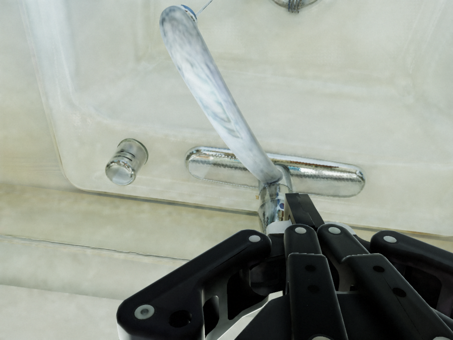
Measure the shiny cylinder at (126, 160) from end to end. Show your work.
Real size ≈ 6.8 cm
Edge pixels: (112, 182), (140, 141)
Size in the image = √((140 − 112)² + (182 − 141)²) = 50 px
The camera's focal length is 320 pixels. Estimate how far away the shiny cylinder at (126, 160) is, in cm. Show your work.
Distance = focal length × real size / size in the image = 320 × 6.8 / 50 = 43.5 cm
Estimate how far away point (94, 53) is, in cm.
43.1
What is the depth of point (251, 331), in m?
0.080
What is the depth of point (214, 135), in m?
0.440
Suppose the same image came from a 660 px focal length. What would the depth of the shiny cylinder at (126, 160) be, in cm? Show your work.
Distance = focal length × real size / size in the image = 660 × 6.8 / 50 = 89.8 cm
